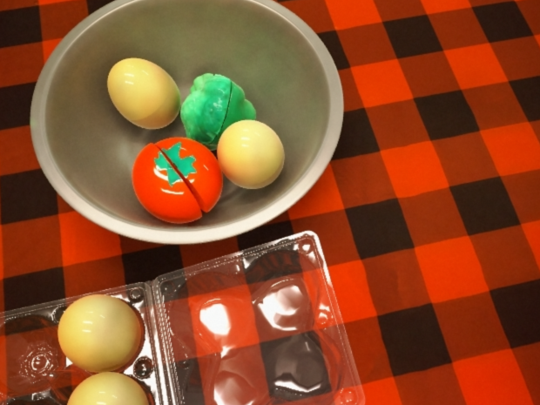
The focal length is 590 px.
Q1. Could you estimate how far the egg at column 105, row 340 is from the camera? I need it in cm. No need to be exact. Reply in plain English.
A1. The estimated depth of the egg at column 105, row 340 from the camera is 33 cm.

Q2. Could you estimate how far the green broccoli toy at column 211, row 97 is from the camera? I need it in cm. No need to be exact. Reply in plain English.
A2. The estimated depth of the green broccoli toy at column 211, row 97 from the camera is 41 cm.

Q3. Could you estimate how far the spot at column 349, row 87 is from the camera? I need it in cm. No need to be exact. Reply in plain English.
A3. The estimated depth of the spot at column 349, row 87 from the camera is 47 cm.

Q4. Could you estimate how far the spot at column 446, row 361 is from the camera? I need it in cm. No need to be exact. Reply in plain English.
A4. The estimated depth of the spot at column 446, row 361 from the camera is 38 cm.

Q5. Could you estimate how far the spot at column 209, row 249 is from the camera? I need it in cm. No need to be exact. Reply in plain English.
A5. The estimated depth of the spot at column 209, row 249 from the camera is 41 cm.

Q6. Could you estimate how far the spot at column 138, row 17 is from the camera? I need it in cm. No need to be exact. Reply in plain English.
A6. The estimated depth of the spot at column 138, row 17 from the camera is 42 cm.

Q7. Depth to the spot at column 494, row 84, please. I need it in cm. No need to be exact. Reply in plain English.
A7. The range from the camera to the spot at column 494, row 84 is 48 cm.

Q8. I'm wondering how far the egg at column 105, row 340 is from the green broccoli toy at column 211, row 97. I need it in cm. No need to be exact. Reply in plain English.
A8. A straight line from the green broccoli toy at column 211, row 97 to the egg at column 105, row 340 would be 18 cm long.

